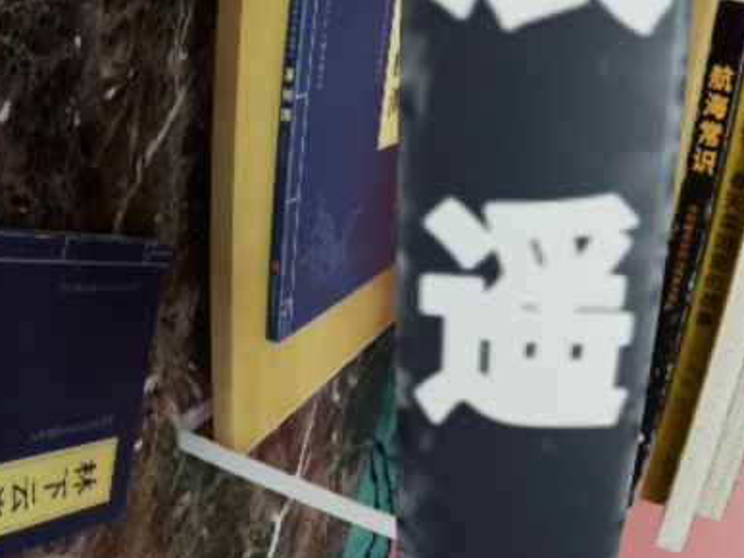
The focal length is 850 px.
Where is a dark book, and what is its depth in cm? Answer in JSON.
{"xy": [595, 37], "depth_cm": 3.1}
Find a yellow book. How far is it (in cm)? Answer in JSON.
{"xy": [729, 197], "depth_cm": 29.1}
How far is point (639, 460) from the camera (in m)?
0.335
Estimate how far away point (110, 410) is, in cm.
33.6
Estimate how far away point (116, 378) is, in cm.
33.5
